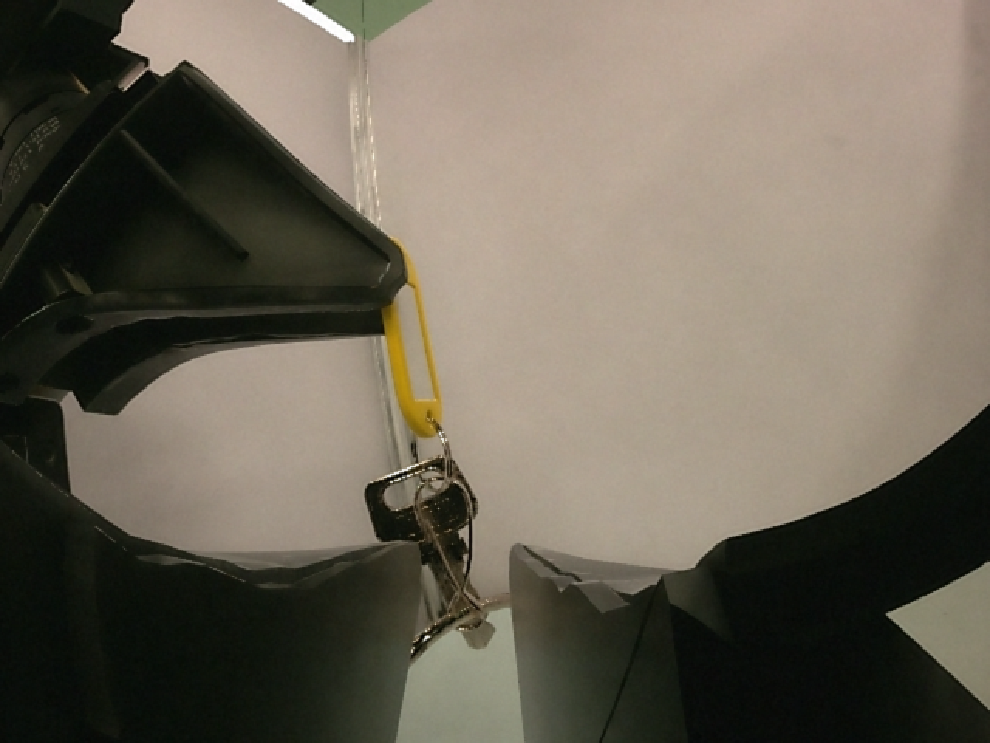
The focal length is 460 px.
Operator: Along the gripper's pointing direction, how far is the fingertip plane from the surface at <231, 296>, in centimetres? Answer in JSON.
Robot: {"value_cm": 1.4}
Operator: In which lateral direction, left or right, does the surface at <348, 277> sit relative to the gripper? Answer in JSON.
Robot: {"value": "left"}
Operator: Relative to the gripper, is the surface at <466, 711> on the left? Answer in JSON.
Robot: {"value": true}
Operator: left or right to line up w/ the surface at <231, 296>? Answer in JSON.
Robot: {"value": "left"}
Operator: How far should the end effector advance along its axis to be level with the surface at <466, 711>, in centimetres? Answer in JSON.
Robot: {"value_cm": 8.1}
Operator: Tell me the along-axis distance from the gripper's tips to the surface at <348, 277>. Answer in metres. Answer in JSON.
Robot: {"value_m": 0.022}
